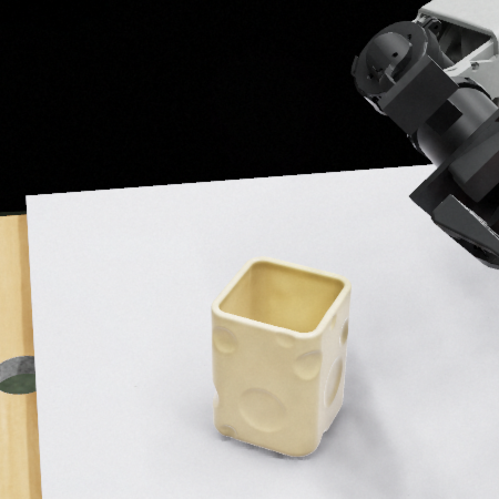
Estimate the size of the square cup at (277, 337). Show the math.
True size: about 13.3 cm
Edge pixels: (269, 449), (284, 260)
Size in pixels = sqrt((284 - 269)^2 + (449 - 260)^2) = 190 px
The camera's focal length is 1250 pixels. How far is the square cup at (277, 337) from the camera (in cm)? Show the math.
Depth = focal length * true size / size in pixels = 1250 * 13.3 / 190 = 87.5 cm
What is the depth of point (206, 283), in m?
1.06
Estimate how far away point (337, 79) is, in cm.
222.4
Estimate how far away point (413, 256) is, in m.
1.11
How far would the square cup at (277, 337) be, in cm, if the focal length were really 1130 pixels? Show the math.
Depth = focal length * true size / size in pixels = 1130 * 13.3 / 190 = 79.1 cm
